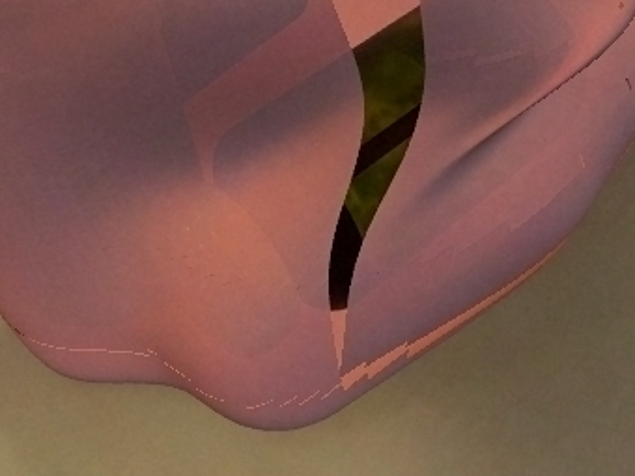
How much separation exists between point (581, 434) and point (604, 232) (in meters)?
0.059

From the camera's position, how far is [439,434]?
18.0cm

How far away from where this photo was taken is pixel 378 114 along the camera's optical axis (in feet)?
0.590

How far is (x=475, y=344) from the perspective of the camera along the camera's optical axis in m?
0.195

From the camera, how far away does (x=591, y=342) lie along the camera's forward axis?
191 mm

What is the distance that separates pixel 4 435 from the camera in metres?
0.195

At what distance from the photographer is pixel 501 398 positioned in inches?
7.26

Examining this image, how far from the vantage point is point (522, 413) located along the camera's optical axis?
18.1cm

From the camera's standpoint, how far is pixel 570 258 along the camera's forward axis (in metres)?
0.209

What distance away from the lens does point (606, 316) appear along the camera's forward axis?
0.196 meters

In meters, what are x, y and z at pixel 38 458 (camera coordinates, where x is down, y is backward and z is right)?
(0.048, -0.189, -0.061)

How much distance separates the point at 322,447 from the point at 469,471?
0.031 meters

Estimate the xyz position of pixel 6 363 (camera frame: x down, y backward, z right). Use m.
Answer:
(0.030, -0.210, -0.075)

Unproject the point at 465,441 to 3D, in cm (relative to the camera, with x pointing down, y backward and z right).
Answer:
(4.2, -17.8, 3.1)
